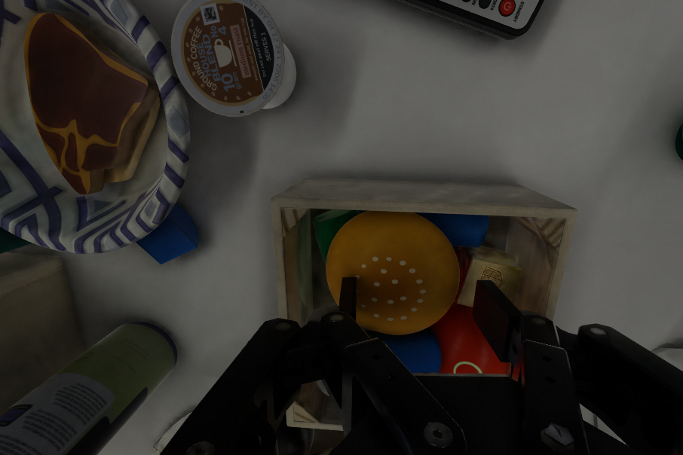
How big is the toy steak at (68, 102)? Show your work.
Actual size ≈ 6.5 cm
Opposite edges: (41, 139), (108, 49)
Apparent size = sqrt((108 - 41)^2 + (139 - 49)^2) = 112 px
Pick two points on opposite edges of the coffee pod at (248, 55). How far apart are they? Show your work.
Actual size ≈ 5.5 cm
Opposite edges: (171, 55), (291, 55)
Apparent size = 291 - 171 = 120 px
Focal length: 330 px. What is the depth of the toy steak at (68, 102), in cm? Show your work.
Distance = focal length * actual size / apparent size = 330 * 6.5 / 112 = 19.2 cm
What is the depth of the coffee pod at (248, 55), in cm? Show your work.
Distance = focal length * actual size / apparent size = 330 * 5.5 / 120 = 15.1 cm
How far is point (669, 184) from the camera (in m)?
0.19
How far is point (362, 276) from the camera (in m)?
0.16
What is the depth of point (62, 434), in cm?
16.2
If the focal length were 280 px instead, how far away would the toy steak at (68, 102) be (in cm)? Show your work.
Distance = focal length * actual size / apparent size = 280 * 6.5 / 112 = 16.2 cm
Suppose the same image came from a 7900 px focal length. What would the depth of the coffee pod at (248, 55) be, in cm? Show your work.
Distance = focal length * actual size / apparent size = 7900 * 5.5 / 120 = 362.1 cm
